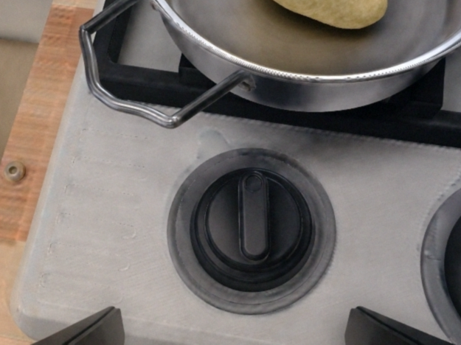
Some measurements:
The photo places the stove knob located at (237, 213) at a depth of 13.9 cm.
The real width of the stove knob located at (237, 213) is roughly 3.4 cm.
